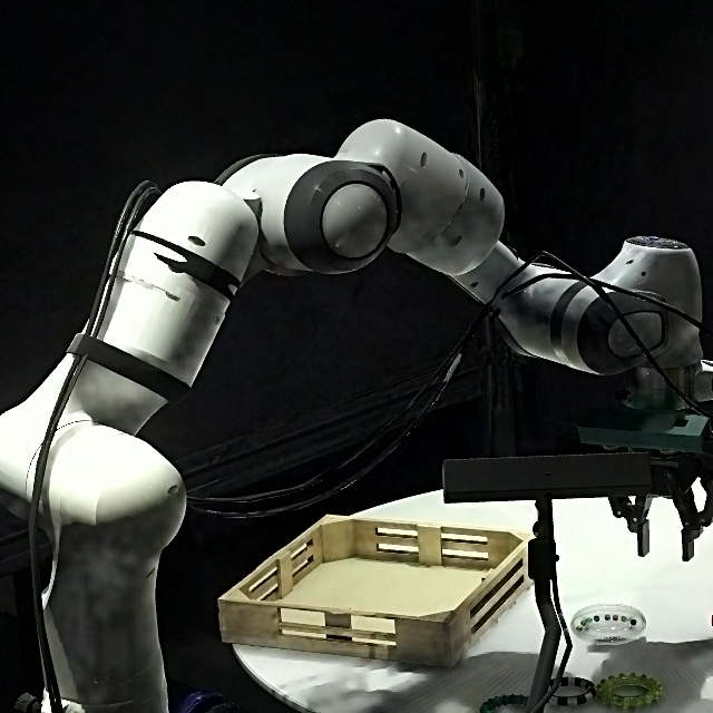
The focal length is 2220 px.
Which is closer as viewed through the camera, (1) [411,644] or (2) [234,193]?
(2) [234,193]

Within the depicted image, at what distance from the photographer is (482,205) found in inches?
84.72

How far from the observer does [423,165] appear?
83.31 inches

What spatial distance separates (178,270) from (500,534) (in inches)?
32.13

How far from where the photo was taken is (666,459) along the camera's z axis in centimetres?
239.8

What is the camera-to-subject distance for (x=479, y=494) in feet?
6.16

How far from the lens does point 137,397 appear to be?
2.02 m

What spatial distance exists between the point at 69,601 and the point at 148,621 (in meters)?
0.08

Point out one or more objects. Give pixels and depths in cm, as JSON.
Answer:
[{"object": "clear ring", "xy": [594, 634], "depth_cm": 243.9}, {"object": "wooden tray", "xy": [306, 607], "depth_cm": 246.5}]

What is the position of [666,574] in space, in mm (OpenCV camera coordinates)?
(370, 260, 2644)

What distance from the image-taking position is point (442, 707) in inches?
91.05

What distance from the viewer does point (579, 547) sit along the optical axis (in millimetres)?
2752

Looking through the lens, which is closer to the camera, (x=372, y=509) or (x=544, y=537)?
(x=544, y=537)

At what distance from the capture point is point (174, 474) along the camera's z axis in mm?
1938

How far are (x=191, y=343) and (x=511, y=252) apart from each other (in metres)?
0.48

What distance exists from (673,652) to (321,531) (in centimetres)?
51.5

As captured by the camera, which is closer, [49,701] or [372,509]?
[49,701]

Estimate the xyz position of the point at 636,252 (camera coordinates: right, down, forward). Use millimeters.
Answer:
(293, -109, 2317)
